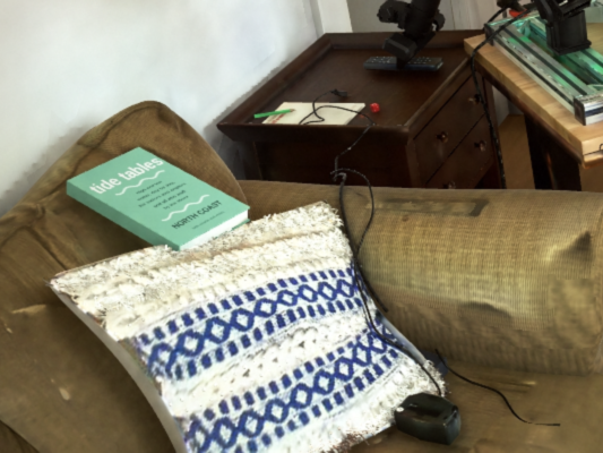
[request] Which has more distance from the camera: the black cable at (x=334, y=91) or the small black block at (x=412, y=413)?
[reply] black cable
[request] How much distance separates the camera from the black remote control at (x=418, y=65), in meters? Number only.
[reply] 2.59
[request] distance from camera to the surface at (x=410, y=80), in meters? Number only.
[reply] 2.58
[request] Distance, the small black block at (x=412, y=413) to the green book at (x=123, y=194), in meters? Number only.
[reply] 0.54
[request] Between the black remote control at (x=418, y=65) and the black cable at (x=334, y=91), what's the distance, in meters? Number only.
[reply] 0.19
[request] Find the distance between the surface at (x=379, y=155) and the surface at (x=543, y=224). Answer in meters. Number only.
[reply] 0.62
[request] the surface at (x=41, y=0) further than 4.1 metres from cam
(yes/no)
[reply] No.
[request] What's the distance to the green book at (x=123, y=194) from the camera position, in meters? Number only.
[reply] 1.86
